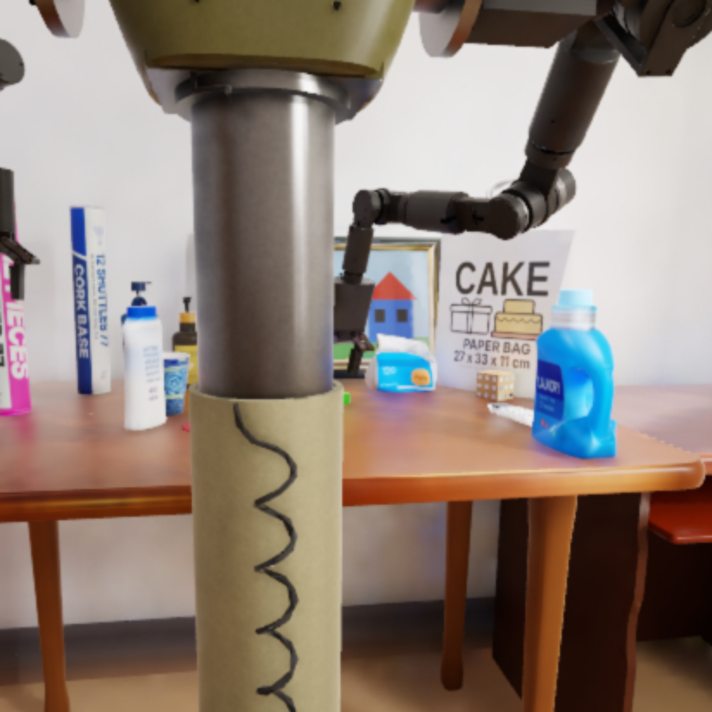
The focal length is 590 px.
Is the blue tissue pack near x=387, y=370 nearer than 60 cm to the camera or not? True or false?

False.

Estimate the camera's range to the spot at x=325, y=294. Give it in centimeters. Reply in plain English.

The spot at x=325, y=294 has a depth from the camera of 56.1 cm.

57 cm — is the large blue liquid bottle near x=565, y=405 closer than that to the camera? True or false?

False.

The spot at x=567, y=292 is further than the spot at x=272, y=0 by how much, in centimeters? Reply in plain English.

The depth of the spot at x=567, y=292 exceeds that of the spot at x=272, y=0 by 43.4 cm.

Estimate how far from the lens the white lotion bottle near x=139, y=403 is. Give it in centimeters. Reply in plain English.

From the look of it, the white lotion bottle near x=139, y=403 is 95.8 cm from the camera.

Of the spot at x=76, y=213 and the spot at x=241, y=7, which one is farther from the camera? Reply in plain English.

In terms of distance to the camera, between the spot at x=241, y=7 and the spot at x=76, y=213 the larger belongs to the spot at x=76, y=213.

Estimate the distance between the camera and the spot at x=424, y=377. Give it in centimeters. Reply in plain English.

The spot at x=424, y=377 lies at roughly 131.7 cm from the camera.

